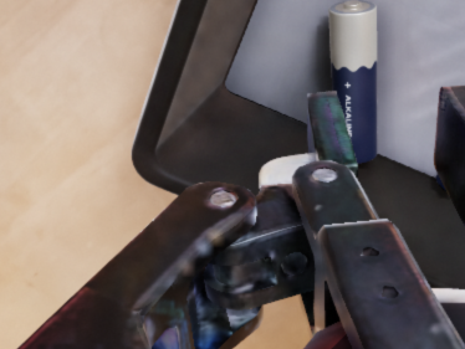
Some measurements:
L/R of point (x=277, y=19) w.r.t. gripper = left
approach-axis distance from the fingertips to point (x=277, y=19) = 2.4 in
